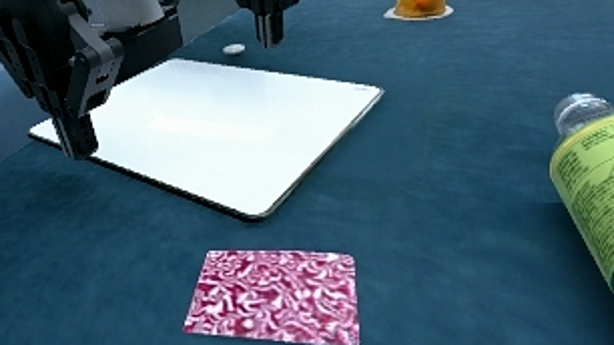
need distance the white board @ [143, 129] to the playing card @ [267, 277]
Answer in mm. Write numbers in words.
Two hundred sixteen millimetres.
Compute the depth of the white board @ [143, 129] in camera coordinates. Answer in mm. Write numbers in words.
Three hundred fifty-seven millimetres.
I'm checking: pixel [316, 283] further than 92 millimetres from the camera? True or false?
True.
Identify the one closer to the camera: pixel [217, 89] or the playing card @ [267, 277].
The playing card @ [267, 277].
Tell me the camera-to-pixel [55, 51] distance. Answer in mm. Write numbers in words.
Two hundred nine millimetres.
